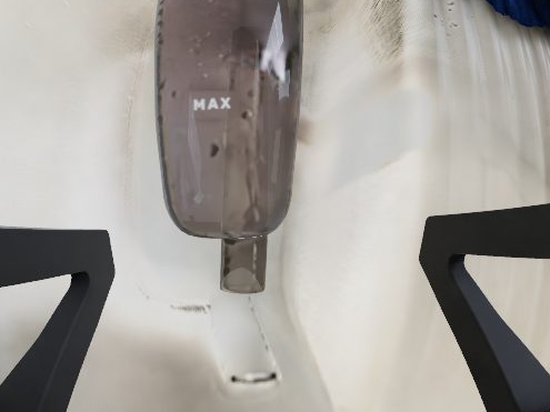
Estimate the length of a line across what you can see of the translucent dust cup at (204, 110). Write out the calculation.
Physical size ~ 9.2 cm
Endpoints: (154, 110), (299, 110)
Size in the image = 299 - 154 = 145 px
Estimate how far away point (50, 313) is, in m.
0.12
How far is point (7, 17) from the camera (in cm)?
16.2
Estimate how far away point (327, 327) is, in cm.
17.0
